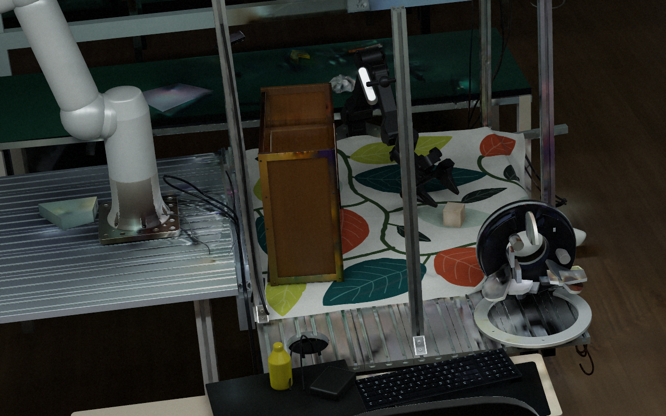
Estimate how far from the lens the grey-green block at pixel (x=69, y=209) is.
Answer: 4.37 m.
Distance, the black square box at pixel (x=333, y=381) to the yellow bottle at pixel (x=282, y=359)?
Answer: 0.13 m.
Next: the spot at pixel (x=618, y=309) or the keyboard at pixel (x=497, y=363), which is closer to the camera?
Answer: The keyboard at pixel (x=497, y=363).
What's the depth to the yellow bottle at pixel (x=282, y=359)?
Answer: 3.66 m.
What's the depth of the spot at pixel (x=514, y=169) in this frame?
Answer: 4.71 m.
